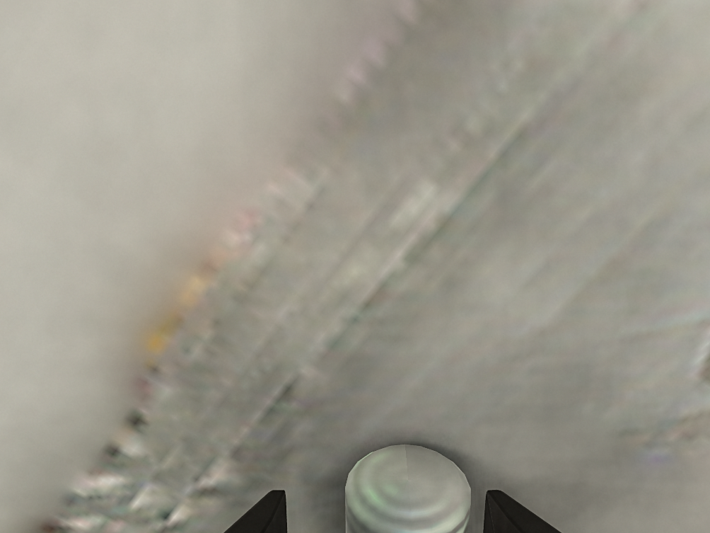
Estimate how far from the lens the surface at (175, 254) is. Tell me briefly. Somewhere near 10.7 cm.
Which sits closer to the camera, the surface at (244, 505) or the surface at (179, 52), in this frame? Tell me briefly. The surface at (179, 52), by the look of it.
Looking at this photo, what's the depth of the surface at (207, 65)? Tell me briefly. Maybe 9.4 cm.
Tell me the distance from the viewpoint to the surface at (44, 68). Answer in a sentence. It's about 9.5 cm away.
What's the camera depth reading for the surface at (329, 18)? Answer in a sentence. It's about 9.1 cm away.
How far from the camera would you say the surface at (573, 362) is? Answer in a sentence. The depth is 11.4 cm.
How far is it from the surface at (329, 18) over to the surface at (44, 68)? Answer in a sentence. That's roughly 4.6 cm.
